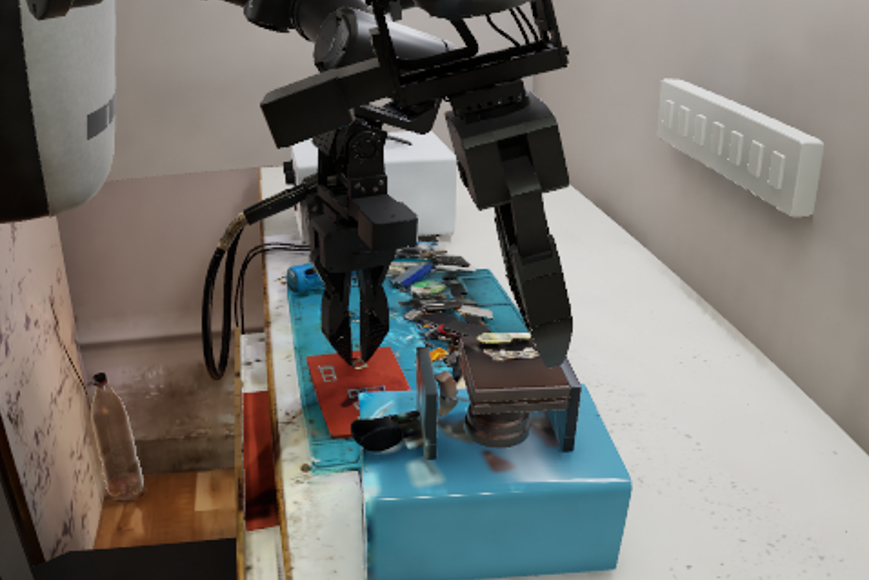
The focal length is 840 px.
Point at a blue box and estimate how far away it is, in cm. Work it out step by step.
Location: (486, 459)
Endpoints: (361, 466), (616, 447)
Size in pixels = √((616 - 361)² + (466 - 447)²) = 256 px
Actual size ≈ 20.9 cm
Depth = focal length × actual size / size in pixels = 840 × 20.9 / 256 = 68.6 cm
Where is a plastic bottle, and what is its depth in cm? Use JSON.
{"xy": [102, 417], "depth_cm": 185.6}
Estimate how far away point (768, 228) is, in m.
0.95
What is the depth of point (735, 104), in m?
0.96
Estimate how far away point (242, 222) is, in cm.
122.8
